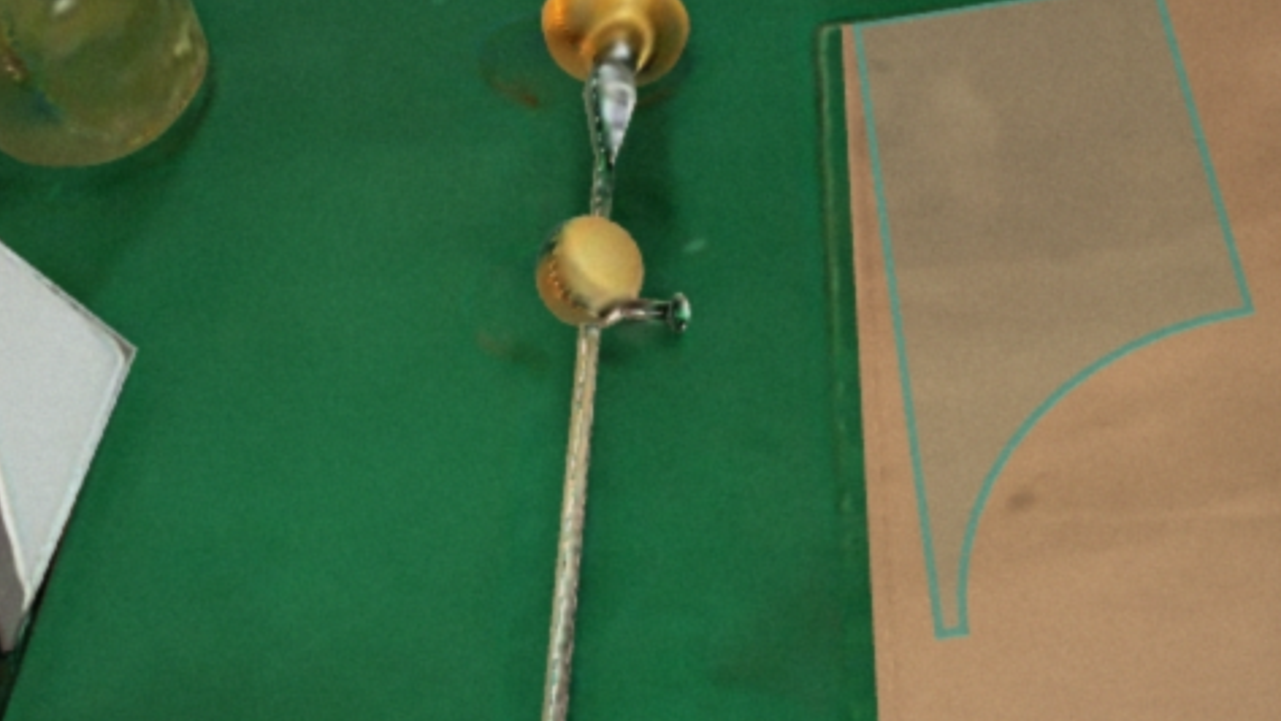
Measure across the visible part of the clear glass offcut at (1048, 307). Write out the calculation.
Real size ≈ 9.9 cm
Edges: (894, 328), (1245, 281)
Apparent size = sqrt((1245 - 894)^2 + (328 - 281)^2) = 354 px
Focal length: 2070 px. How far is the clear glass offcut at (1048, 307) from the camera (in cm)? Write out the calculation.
Distance from the camera = focal length * real size / apparent size = 2070 * 9.9 / 354 = 57.9 cm
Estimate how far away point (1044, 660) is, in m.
0.520
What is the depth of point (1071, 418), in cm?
56.7
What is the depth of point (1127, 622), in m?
0.522
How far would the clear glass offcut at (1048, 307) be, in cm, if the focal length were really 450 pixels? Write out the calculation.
Distance from the camera = focal length * real size / apparent size = 450 * 9.9 / 354 = 12.6 cm
